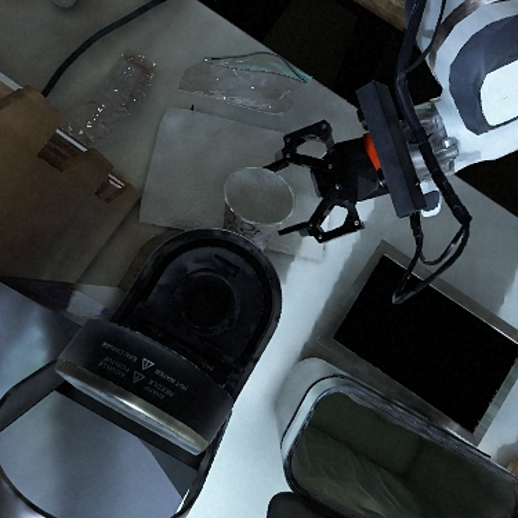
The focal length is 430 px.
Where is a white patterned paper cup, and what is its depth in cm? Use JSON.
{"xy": [263, 214], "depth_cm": 60.1}
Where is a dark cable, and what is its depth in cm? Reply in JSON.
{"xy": [62, 68], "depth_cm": 61.7}
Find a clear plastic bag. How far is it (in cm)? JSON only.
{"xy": [264, 91], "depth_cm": 57.1}
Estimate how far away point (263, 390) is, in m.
0.628
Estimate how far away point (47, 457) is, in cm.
29.8
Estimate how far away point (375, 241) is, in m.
0.658
